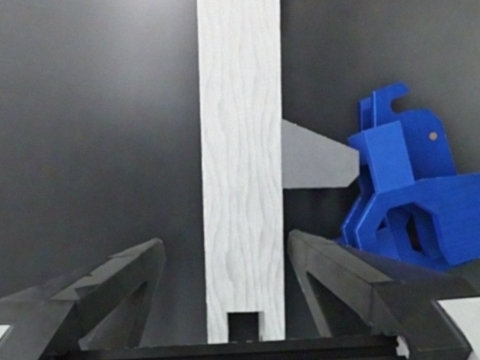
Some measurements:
[request] Tell me the along-axis distance from the gripper's tips to the post near (234, 145).
[reply] 0.013 meters
[request] How far left or right of the fingertips is the post near (234, 145)?
[reply] 0.004 meters to the right
[request] How far laterally do the gripper fingers have to travel to be aligned with pixel (62, 66)?
[reply] 0.080 meters to the left
